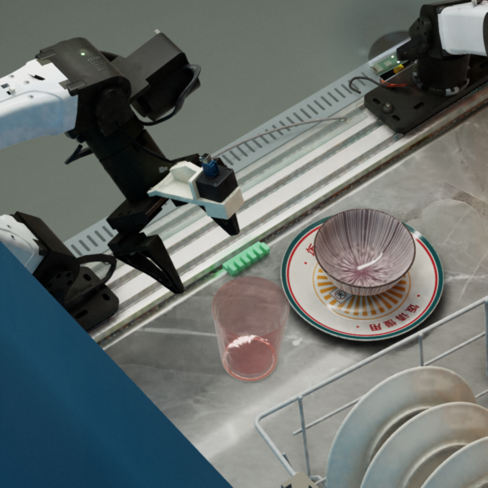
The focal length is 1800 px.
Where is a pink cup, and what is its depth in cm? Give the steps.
Pixel: (257, 322)
Opposite edges: (250, 276), (250, 381)
Apparent size = 381 − 276 = 105 px
Physical size ≈ 11.4 cm
Depth = focal length × physical size / apparent size = 1800 × 11.4 / 105 = 195.4 cm
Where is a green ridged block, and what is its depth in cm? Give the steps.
Pixel: (262, 249)
Opposite edges: (226, 271), (267, 245)
Apparent size = √((267 − 226)² + (271 − 245)²) = 49 px
Physical size ≈ 5.5 cm
Depth = focal length × physical size / apparent size = 1800 × 5.5 / 49 = 202.0 cm
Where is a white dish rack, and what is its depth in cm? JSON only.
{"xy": [367, 360], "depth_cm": 180.2}
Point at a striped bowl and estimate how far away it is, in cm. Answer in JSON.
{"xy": [376, 263], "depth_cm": 200.1}
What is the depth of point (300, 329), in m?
1.970
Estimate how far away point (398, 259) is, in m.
1.989
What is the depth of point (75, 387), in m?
0.839
